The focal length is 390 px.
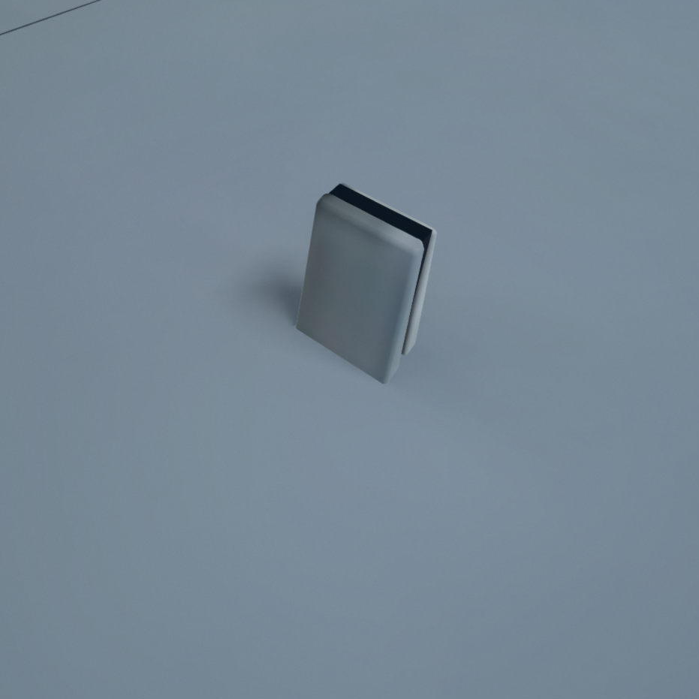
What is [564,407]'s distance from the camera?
0.488 feet

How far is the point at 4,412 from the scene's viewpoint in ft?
0.42

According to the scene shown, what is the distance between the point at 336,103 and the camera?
24.5 centimetres

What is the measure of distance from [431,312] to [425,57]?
227mm

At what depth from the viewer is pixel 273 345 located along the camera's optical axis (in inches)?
5.96

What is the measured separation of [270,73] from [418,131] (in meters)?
0.11

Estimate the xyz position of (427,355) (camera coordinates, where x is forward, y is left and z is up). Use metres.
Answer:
(0.155, -0.030, -0.002)

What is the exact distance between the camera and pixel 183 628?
10.3 centimetres

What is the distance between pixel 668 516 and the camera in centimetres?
13.1

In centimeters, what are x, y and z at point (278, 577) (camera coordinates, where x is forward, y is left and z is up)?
(11.1, 2.1, -6.7)

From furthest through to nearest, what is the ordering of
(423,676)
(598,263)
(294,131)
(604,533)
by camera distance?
(294,131), (598,263), (604,533), (423,676)

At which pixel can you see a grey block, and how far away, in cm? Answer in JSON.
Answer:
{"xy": [383, 316], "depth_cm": 12.2}

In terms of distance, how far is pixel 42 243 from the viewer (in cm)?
16.8

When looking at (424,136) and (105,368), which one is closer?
(105,368)

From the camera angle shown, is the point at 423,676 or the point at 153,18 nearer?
the point at 423,676

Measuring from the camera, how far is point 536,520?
126mm

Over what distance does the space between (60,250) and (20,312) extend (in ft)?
0.11

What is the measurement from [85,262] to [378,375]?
13.5cm
